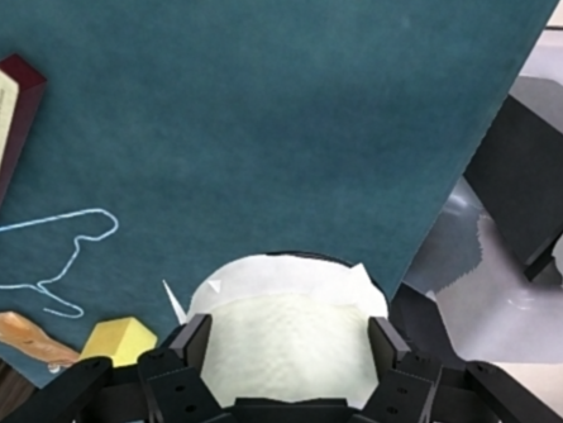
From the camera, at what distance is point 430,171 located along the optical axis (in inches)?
12.45

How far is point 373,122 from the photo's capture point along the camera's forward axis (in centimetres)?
29.2

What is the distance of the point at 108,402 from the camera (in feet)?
0.288

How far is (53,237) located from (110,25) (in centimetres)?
26.9

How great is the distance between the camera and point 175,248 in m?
0.399

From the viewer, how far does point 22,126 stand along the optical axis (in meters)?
0.296

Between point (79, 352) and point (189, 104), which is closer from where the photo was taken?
point (189, 104)

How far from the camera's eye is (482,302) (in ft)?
1.476

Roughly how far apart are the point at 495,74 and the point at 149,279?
0.453m

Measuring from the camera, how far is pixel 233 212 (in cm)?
35.9

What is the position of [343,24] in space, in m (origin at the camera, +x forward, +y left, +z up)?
(0.253, -0.046, 0.130)

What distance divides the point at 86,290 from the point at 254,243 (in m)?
0.281

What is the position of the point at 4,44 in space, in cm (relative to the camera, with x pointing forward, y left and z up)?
(27.5, 21.4, 12.1)

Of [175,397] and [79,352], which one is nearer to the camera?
[175,397]

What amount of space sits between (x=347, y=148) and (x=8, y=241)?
1.420 feet

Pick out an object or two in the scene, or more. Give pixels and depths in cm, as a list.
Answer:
- dark red long box [4, 99]: 26.7 cm
- orange spout pouch [41, 345]: 52.5 cm

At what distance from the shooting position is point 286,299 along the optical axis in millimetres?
142

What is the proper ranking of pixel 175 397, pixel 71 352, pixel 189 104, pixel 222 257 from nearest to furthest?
1. pixel 175 397
2. pixel 189 104
3. pixel 222 257
4. pixel 71 352
